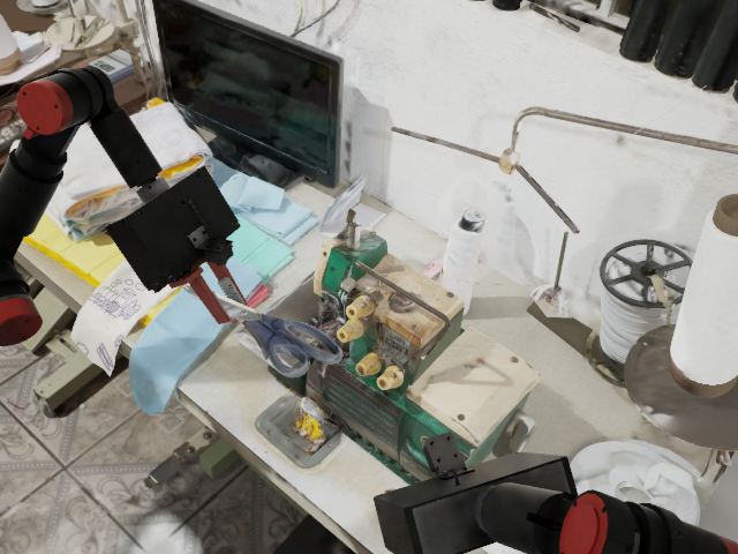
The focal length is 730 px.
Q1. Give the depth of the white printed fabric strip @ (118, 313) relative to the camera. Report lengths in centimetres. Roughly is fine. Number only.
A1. 111

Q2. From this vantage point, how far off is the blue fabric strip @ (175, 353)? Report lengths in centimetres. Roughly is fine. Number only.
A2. 106

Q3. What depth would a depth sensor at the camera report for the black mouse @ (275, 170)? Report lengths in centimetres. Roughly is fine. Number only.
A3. 134

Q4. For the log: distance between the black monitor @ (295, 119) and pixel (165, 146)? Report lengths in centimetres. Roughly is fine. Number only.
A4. 24

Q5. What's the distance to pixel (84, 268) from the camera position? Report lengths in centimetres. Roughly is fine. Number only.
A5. 116

